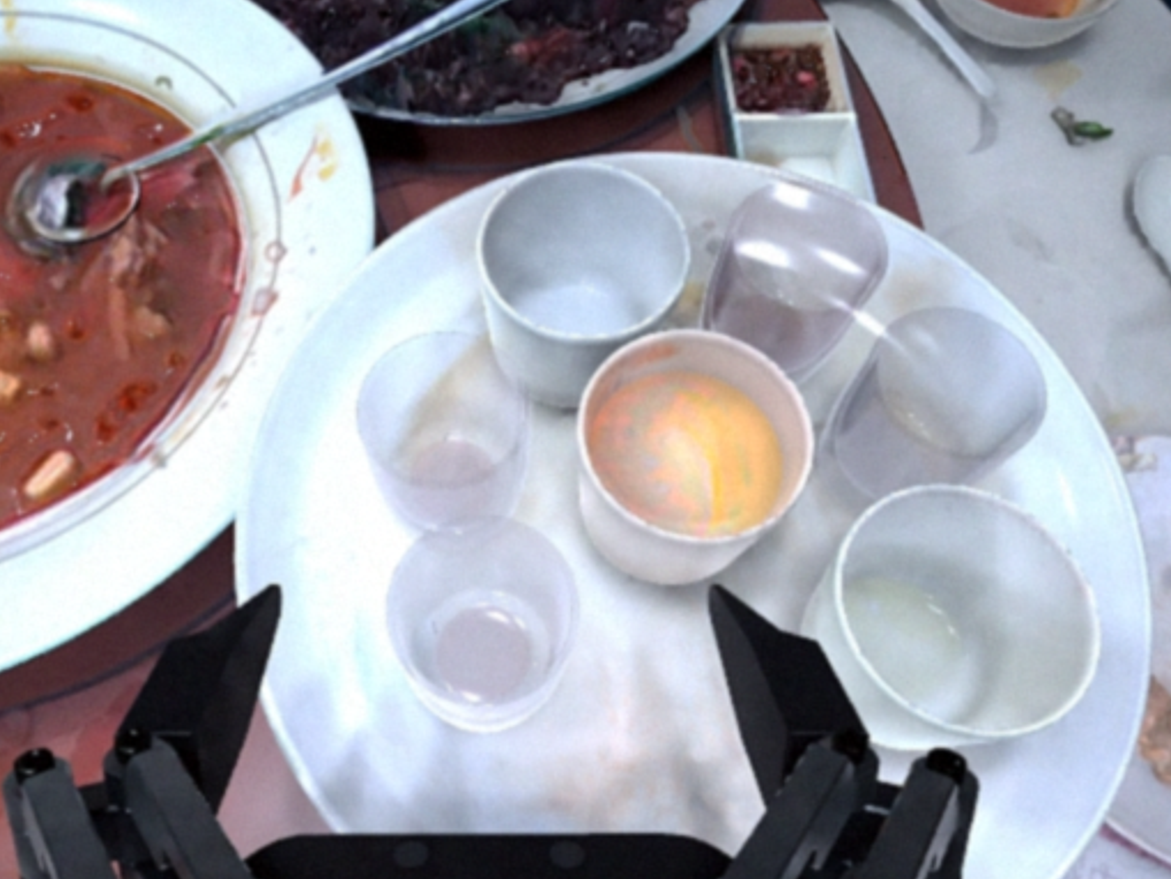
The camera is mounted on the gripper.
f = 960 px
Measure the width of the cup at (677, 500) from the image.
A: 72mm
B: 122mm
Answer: A: 72mm
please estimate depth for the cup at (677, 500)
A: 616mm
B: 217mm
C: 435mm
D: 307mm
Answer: D: 307mm
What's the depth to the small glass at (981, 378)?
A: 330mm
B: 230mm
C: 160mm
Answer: A: 330mm
